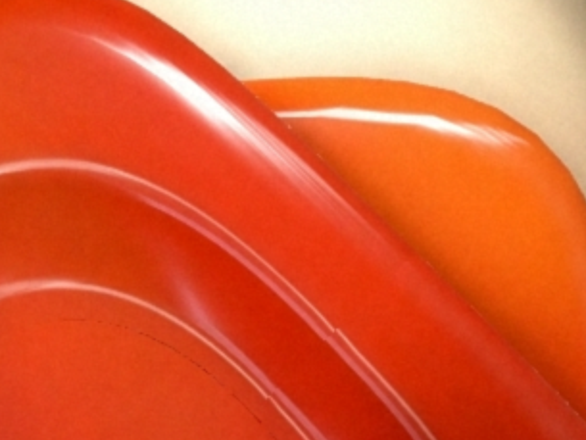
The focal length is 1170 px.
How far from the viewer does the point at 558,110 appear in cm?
16.6

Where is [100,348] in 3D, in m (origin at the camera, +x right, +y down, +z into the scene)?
(-0.030, 0.020, 0.178)

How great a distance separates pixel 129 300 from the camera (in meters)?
0.176

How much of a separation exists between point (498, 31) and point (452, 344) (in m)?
0.045

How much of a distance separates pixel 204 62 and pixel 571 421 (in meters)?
0.067

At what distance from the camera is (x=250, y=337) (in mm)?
168

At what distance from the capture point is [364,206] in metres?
0.155

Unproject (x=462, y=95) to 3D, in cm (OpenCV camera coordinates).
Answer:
(2.3, -1.7, 16.2)

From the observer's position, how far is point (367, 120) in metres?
0.162

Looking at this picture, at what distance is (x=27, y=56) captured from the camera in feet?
0.527

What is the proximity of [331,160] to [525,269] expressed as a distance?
3.0 cm

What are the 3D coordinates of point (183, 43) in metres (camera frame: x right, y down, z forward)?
(-0.015, -0.024, 0.158)

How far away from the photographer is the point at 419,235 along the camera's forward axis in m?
0.161

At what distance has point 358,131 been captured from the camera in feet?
0.531

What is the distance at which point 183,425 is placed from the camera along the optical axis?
0.579ft
